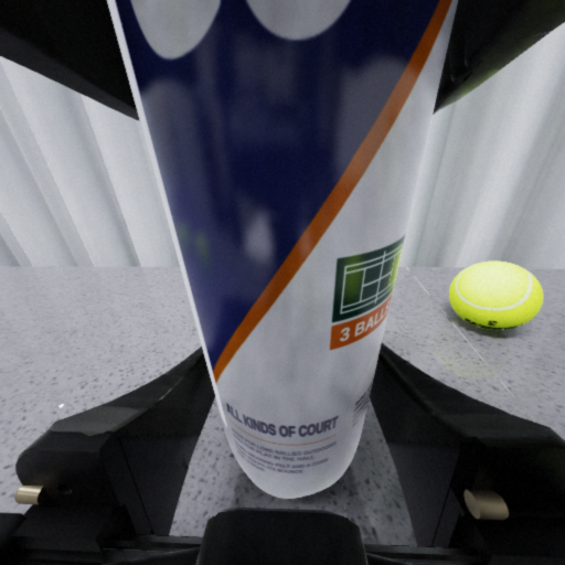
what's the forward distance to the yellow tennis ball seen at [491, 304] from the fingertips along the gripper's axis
about 9 centimetres
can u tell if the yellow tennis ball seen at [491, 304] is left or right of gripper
right
